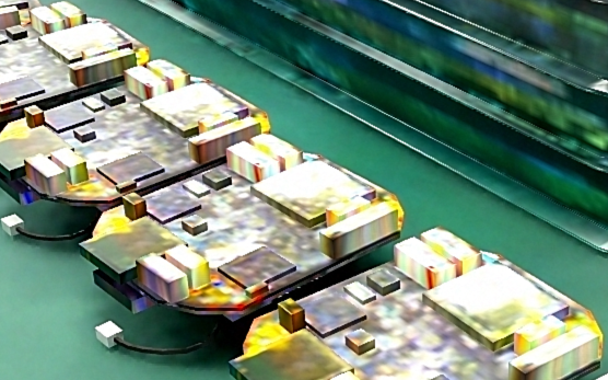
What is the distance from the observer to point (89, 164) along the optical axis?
29.2 centimetres

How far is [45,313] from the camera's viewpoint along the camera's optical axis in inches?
10.62

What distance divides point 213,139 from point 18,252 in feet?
0.162

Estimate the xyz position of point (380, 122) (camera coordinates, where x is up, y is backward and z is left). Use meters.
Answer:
(0.017, -0.334, -0.019)

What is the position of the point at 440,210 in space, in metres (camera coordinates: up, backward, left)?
(-0.005, -0.297, -0.031)

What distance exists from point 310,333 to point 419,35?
106 mm

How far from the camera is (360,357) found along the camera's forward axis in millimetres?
224

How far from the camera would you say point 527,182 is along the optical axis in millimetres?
299

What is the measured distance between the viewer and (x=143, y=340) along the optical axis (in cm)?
26.0

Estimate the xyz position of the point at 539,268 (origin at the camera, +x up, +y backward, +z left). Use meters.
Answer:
(-0.016, -0.273, -0.049)

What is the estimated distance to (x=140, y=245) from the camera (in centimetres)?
25.5

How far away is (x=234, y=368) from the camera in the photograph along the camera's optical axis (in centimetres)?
22.0

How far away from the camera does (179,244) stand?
25.5 centimetres

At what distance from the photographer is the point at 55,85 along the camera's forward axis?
32.9 centimetres
